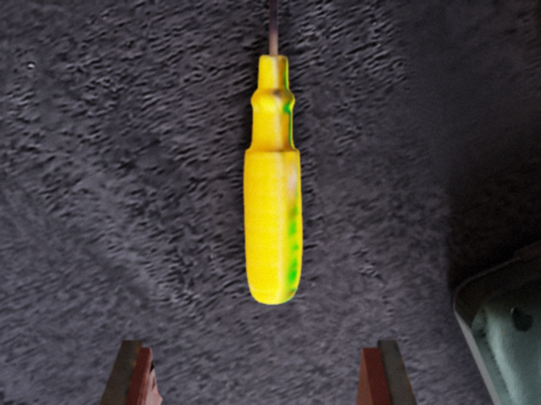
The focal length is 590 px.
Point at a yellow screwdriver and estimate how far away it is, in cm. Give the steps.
Position in the image: (260, 192)
Opposite edges: (268, 54), (275, 304)
Apparent size = sqrt((275 - 268)^2 + (304 - 54)^2) = 250 px
True size ≈ 7.0 cm
Distance from the camera = focal length * true size / apparent size = 590 * 7.0 / 250 = 16.5 cm
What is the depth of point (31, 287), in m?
0.18
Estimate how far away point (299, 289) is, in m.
0.18
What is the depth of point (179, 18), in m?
0.17
